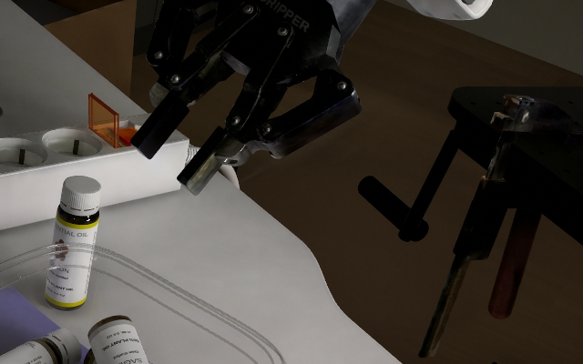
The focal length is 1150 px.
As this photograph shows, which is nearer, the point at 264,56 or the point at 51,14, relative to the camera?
the point at 264,56

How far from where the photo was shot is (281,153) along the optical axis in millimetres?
641

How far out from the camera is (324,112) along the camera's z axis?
623 mm

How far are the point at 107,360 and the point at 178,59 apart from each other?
0.200m

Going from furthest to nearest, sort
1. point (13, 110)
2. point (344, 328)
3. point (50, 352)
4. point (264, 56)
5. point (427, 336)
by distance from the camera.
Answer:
point (427, 336) > point (13, 110) > point (344, 328) > point (264, 56) > point (50, 352)

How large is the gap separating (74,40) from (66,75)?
80.9 cm

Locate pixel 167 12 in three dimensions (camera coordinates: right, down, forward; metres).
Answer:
(-0.072, -0.098, 0.663)

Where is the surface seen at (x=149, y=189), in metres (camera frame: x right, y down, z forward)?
(-0.098, 0.005, 0.791)

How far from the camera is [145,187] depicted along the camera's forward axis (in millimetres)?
787

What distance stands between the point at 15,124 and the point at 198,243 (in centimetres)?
19.0

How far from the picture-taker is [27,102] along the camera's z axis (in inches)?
34.86

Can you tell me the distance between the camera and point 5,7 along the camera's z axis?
1046 millimetres

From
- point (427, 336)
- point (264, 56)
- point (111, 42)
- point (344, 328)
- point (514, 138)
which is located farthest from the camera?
point (111, 42)

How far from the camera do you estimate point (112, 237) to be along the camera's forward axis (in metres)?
0.740

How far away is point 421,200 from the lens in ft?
3.449

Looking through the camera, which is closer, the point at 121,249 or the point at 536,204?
the point at 121,249

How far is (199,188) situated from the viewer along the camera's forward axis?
2.118 feet

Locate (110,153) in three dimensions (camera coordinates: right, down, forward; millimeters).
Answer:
(-119, -19, 751)

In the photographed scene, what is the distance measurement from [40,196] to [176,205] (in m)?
0.105

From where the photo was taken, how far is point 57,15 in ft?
6.149

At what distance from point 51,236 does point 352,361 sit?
0.207 m

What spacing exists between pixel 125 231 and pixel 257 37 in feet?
0.579

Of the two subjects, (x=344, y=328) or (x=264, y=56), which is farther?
(x=344, y=328)
